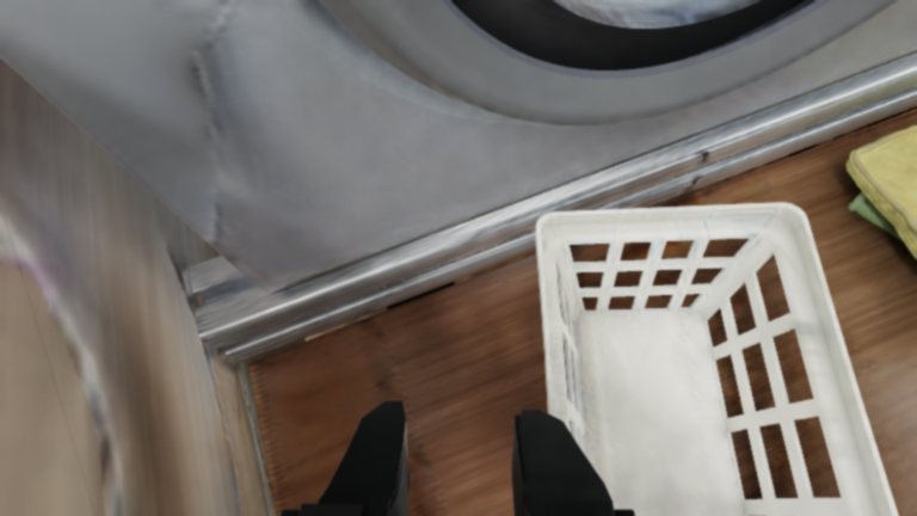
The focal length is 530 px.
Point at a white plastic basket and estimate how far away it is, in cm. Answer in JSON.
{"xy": [669, 467], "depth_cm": 22.2}
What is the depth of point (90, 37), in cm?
11.4
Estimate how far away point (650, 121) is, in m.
0.225
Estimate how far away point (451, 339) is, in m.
0.256
